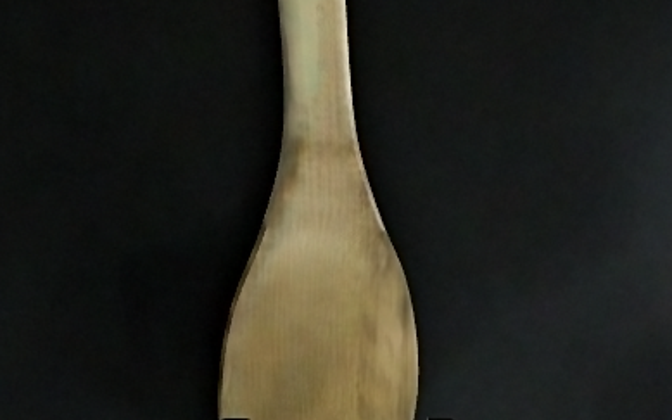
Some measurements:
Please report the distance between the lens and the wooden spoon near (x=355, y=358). 0.20 m
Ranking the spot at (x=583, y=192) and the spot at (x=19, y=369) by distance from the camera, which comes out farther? the spot at (x=583, y=192)
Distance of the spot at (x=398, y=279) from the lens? 0.20 m
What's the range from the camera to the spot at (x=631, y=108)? 0.24 m
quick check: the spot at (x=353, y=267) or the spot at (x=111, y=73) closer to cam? the spot at (x=111, y=73)
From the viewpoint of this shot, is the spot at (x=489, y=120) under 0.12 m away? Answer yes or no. no
